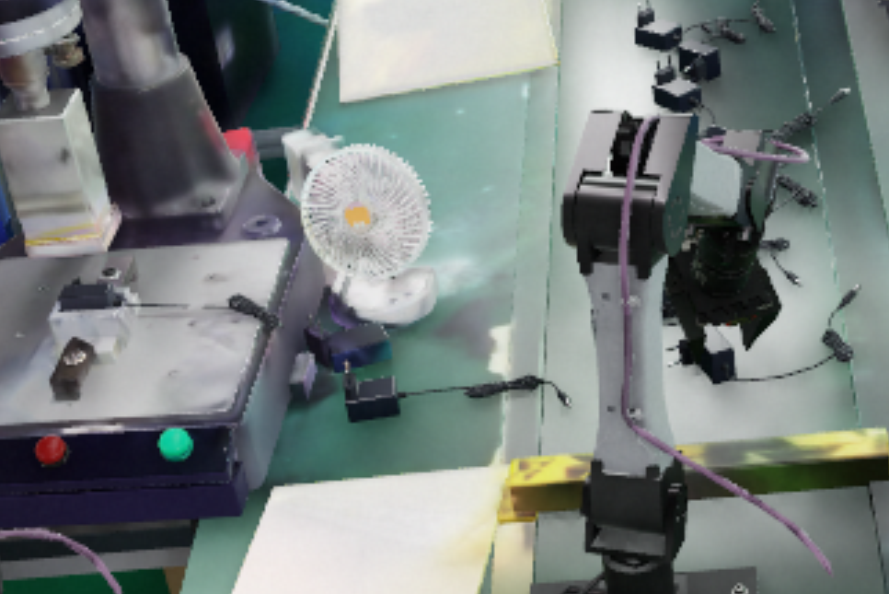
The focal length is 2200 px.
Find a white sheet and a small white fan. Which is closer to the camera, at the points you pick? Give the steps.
White sheet: pixel (305, 592), depth ≈ 206.6 cm
Small white fan: pixel (371, 238), depth ≈ 240.4 cm
Depths: 206.6 < 240.4
Closer: white sheet
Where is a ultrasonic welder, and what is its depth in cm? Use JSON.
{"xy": [26, 15], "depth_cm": 207.9}
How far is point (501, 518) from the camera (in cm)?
212.6
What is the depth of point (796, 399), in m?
2.246
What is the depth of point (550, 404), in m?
2.294
